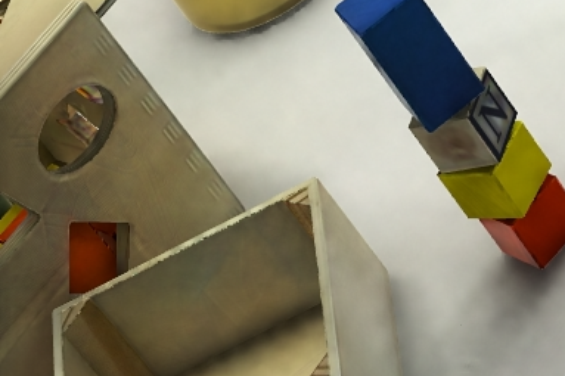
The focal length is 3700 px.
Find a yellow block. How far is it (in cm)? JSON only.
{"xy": [489, 188], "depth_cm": 150.5}
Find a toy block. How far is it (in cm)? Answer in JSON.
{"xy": [494, 120], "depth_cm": 149.9}
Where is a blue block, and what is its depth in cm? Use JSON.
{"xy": [424, 93], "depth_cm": 147.6}
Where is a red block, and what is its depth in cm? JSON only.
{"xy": [550, 208], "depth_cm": 152.5}
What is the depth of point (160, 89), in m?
1.77
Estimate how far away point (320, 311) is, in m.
1.58
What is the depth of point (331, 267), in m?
1.50
